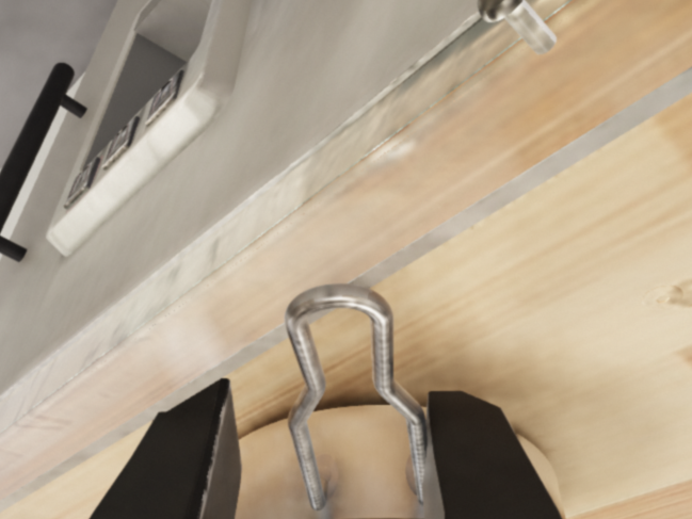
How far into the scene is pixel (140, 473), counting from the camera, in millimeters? 99
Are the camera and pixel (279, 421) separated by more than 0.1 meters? Yep.
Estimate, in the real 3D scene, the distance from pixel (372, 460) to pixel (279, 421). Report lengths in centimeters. 2.5
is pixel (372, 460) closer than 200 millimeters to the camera Yep.
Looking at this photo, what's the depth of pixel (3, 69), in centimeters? 69.4
